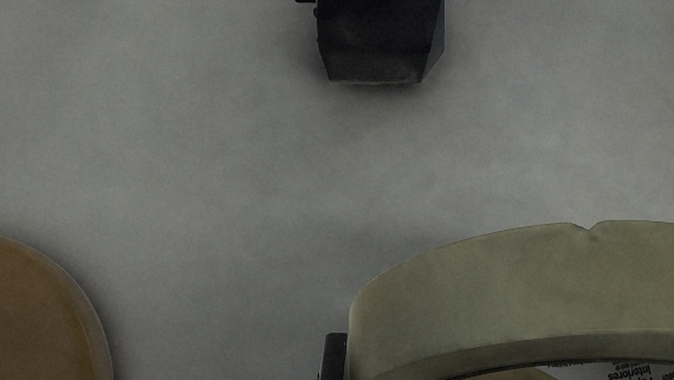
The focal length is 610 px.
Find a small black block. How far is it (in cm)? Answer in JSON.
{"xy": [354, 8], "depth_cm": 25.8}
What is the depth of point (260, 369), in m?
0.238
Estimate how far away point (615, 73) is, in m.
0.300
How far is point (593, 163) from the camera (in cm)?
27.7
